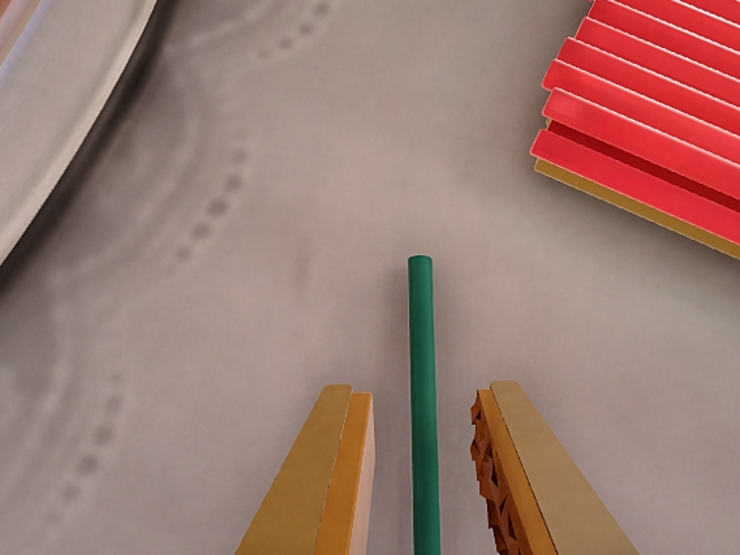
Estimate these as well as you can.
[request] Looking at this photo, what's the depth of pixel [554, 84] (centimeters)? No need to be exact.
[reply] About 8 centimeters.
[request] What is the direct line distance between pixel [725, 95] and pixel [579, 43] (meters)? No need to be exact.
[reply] About 0.03 meters.
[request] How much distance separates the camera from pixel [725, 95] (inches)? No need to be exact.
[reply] About 3 inches.
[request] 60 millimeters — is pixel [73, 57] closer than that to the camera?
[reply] No.
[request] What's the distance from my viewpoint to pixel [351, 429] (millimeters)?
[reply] About 54 millimeters.
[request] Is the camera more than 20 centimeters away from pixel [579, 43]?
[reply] No.
